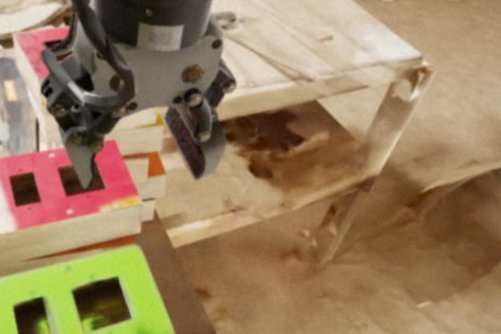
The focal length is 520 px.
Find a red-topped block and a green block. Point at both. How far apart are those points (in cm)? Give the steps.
Red-topped block: pixel (56, 199), depth ≈ 40.4 cm
Green block: pixel (96, 320), depth ≈ 37.3 cm
Gap across the image ≈ 9.4 cm
Depth gap = 40.4 − 37.3 = 3.1 cm
Straight-line distance = √(gap across the image² + depth gap²) = √(9.4² + 3.1²) = 9.9 cm
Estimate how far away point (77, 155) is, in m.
0.302
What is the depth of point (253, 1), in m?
1.144
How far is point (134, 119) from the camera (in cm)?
53.3
